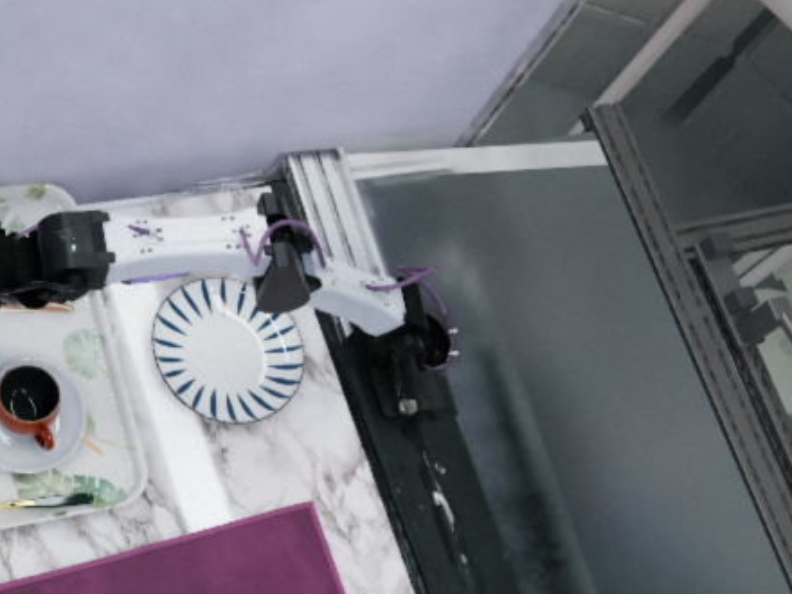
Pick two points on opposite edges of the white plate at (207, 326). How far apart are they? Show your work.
Physical size ≈ 20.9 cm
Edge pixels: (163, 301), (288, 401)
Size in pixels = √((288 - 163)² + (401 - 301)²) = 160 px
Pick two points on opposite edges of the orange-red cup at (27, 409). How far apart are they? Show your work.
Physical size ≈ 8.8 cm
Edge pixels: (14, 435), (48, 370)
Size in pixels = √((48 - 14)² + (435 - 370)²) = 73 px
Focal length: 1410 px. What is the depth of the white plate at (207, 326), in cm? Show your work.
Depth = focal length · physical size / size in pixels = 1410 · 20.9 / 160 = 184.2 cm
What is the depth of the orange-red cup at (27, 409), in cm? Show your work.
Depth = focal length · physical size / size in pixels = 1410 · 8.8 / 73 = 170.0 cm
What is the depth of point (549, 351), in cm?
201.3
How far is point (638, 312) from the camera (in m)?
2.083
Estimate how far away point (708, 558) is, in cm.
196.9
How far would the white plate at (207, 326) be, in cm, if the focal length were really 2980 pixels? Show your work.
Depth = focal length · physical size / size in pixels = 2980 · 20.9 / 160 = 389.3 cm
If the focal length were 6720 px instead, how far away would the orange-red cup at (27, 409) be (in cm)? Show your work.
Depth = focal length · physical size / size in pixels = 6720 · 8.8 / 73 = 810.1 cm
